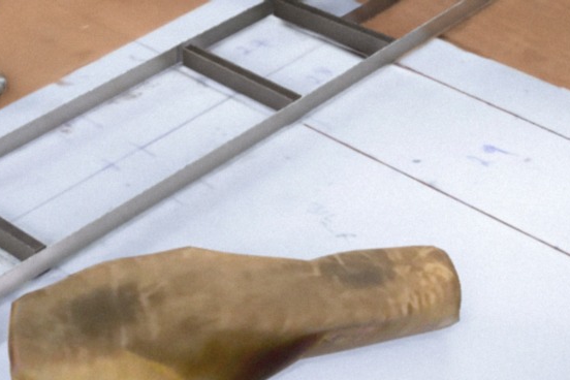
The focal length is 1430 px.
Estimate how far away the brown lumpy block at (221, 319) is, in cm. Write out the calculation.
Actual span ≈ 14.5 cm
Opposite edges: (9, 357), (458, 278)
Span in pixels = sqrt((458 - 9)^2 + (357 - 278)^2) = 456 px
Distance from the camera = focal length * actual span / span in pixels = 1430 * 14.5 / 456 = 45.5 cm
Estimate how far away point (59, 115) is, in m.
0.579
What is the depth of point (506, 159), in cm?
57.3
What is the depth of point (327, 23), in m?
0.645
